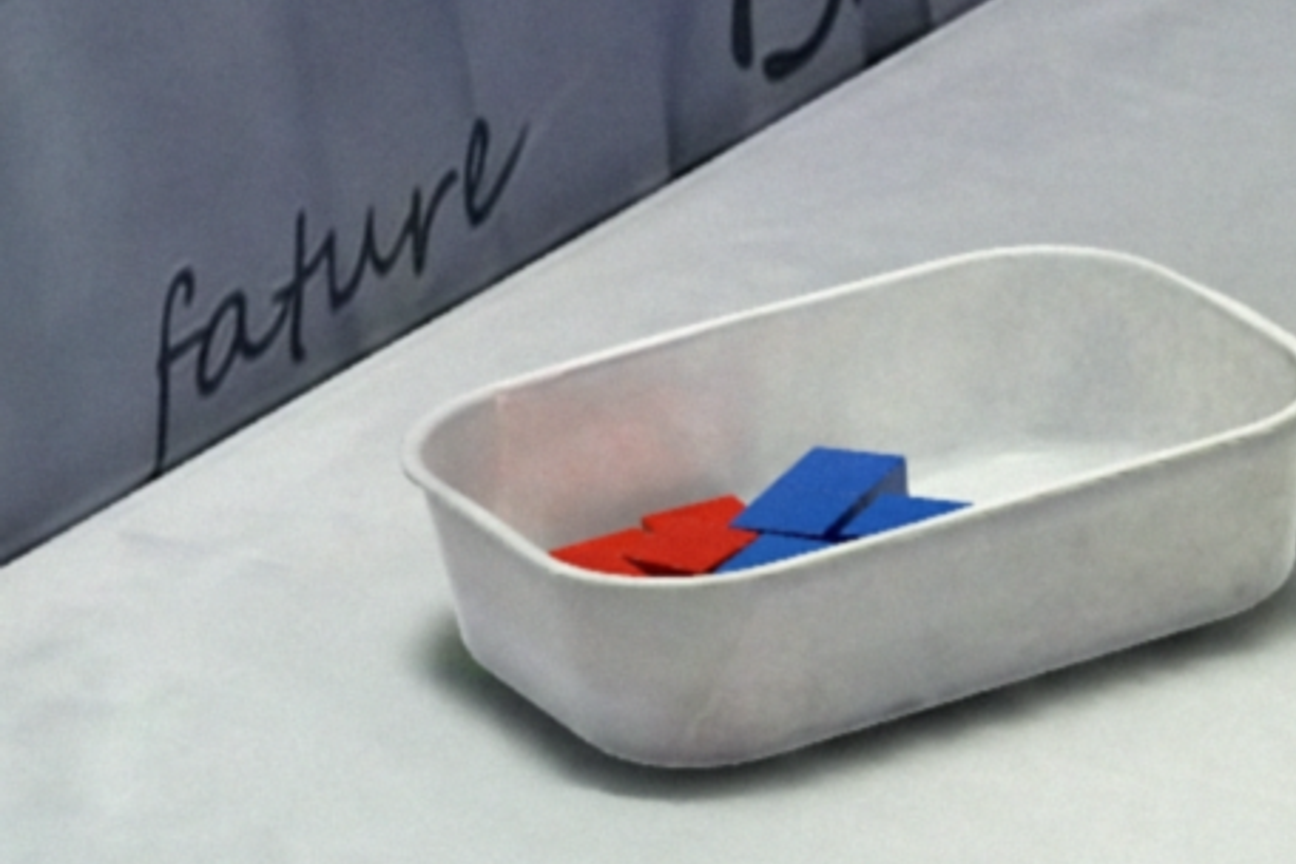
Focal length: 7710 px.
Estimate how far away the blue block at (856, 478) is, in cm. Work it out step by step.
Physical size ≈ 3.7 cm
Endpoints: (787, 471), (908, 484)
Size in the image = sqrt((908 - 787)^2 + (484 - 471)^2) = 122 px
Depth = focal length * physical size / size in the image = 7710 * 3.7 / 122 = 233.8 cm
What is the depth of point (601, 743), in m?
2.245
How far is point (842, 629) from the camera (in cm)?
222.9
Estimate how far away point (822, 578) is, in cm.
221.6
